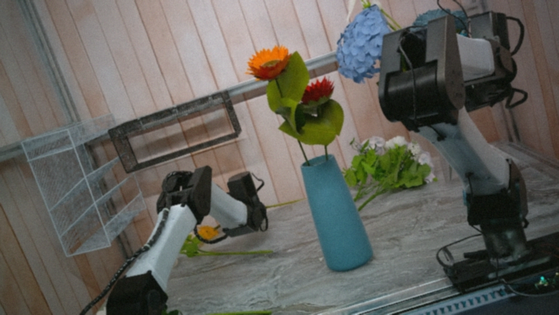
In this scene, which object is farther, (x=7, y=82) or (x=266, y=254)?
(x=7, y=82)

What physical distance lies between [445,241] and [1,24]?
122.6 cm

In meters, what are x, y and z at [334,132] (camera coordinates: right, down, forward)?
(0.100, -0.045, 1.023)

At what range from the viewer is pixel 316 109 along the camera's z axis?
104.0 cm

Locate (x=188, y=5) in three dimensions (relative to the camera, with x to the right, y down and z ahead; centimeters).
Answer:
(-26.2, -43.5, 162.1)

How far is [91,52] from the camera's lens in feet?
5.386

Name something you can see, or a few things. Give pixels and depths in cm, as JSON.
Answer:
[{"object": "red flower", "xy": [311, 100], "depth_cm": 98.0}, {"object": "orange sunflower stem", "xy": [282, 84], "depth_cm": 100.8}, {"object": "blue vase", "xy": [322, 181], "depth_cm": 105.0}, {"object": "white wire tiered basket", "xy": [92, 181], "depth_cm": 153.4}, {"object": "black wire basket", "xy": [236, 127], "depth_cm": 156.3}, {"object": "blue hydrangea flower", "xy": [364, 43], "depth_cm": 120.6}]

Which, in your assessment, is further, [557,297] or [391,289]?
[391,289]

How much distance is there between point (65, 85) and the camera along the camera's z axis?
5.385ft

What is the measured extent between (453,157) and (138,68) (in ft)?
3.664

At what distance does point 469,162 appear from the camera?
0.786 meters

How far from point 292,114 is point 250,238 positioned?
61.5cm

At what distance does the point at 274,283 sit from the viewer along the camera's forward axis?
1.146 m

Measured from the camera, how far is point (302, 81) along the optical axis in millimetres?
978

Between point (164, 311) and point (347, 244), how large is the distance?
37.6 centimetres

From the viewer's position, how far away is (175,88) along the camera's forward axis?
5.446 feet

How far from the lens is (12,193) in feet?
4.232

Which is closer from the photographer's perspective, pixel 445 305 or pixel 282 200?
pixel 445 305
